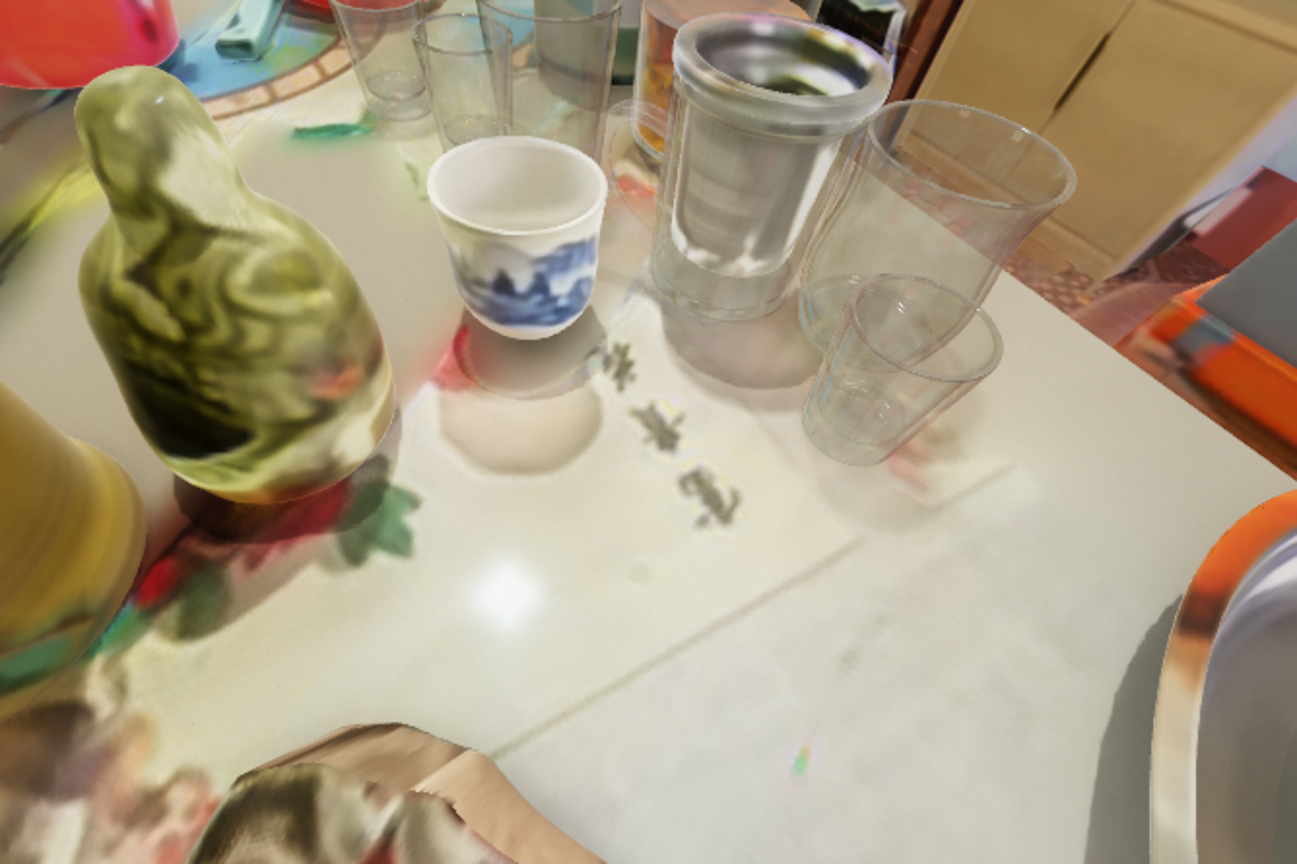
the small blue-white cup @ (550, 189) distance to camera: 22 centimeters
the small blue-white cup @ (550, 189) est. width: 6 centimeters
the olive-green ornament @ (187, 272) grasp width: 6 centimeters
